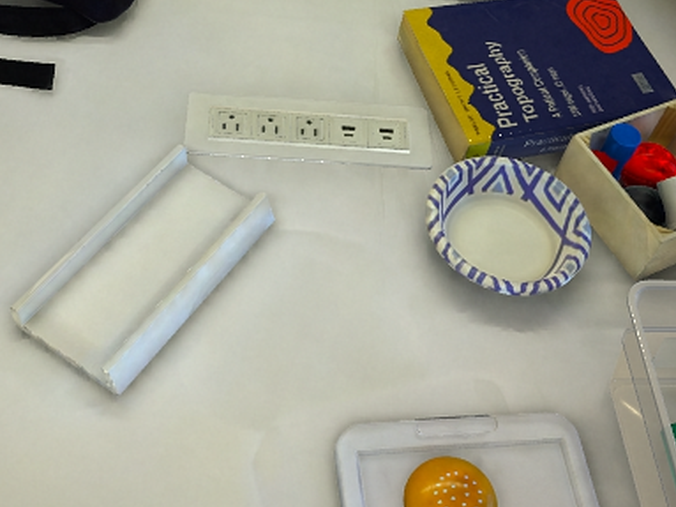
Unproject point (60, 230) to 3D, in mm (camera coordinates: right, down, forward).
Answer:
(-243, -20, 847)

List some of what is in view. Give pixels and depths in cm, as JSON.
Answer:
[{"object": "white tray", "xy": [150, 258], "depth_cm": 83.3}]

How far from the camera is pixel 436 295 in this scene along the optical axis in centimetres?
86.0

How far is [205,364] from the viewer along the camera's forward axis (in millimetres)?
793

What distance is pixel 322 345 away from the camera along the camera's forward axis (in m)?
0.82

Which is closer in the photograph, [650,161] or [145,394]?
[145,394]

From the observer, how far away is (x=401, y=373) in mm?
812

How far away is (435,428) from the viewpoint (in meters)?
0.78

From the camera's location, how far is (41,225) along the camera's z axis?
0.85 m

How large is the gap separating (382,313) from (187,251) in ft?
0.58

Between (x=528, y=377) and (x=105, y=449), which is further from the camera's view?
(x=528, y=377)

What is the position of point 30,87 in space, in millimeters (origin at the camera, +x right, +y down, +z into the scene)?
(-298, -161, 931)

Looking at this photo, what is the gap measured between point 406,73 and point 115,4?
30.7 cm

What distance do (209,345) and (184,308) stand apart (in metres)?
0.04

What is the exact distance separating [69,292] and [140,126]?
0.650ft

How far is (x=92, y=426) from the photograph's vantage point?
0.75 m

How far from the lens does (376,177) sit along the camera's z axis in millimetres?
927

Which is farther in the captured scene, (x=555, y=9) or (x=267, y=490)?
(x=555, y=9)
